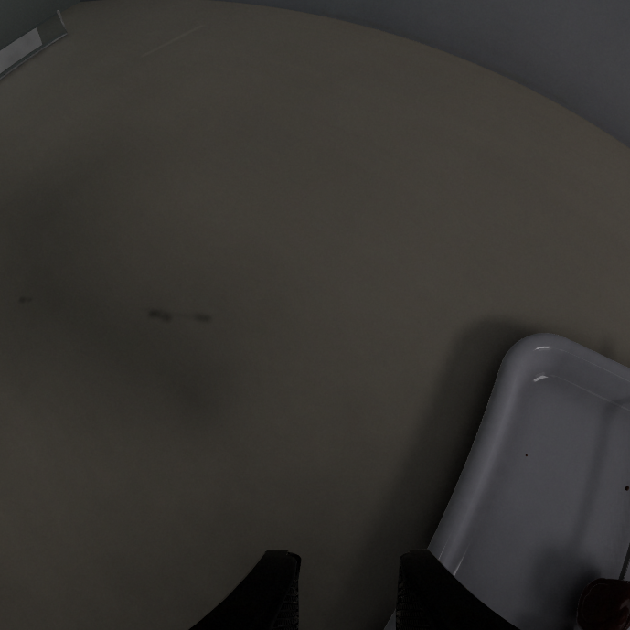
Is the dark red date @ column 610, row 614 inside 80 millimeters of the manipulator's finger tips?
A. Yes
B. No
B
What translation, sideways and vertical only, points the jaws at the spot at column 262, row 293?
A. right by 40 millimeters and down by 74 millimeters
B. left by 40 millimeters and up by 74 millimeters
C. left by 40 millimeters and down by 74 millimeters
D. right by 40 millimeters and up by 74 millimeters
B
For the next grasp on the spot at column 296, row 126, shift left or shift right?
A. left
B. right
A
Work out how much the end effector should move sideways and vertically to point at the spot at column 337, row 240.
A. left by 3 millimeters and down by 103 millimeters
B. left by 3 millimeters and up by 103 millimeters
B
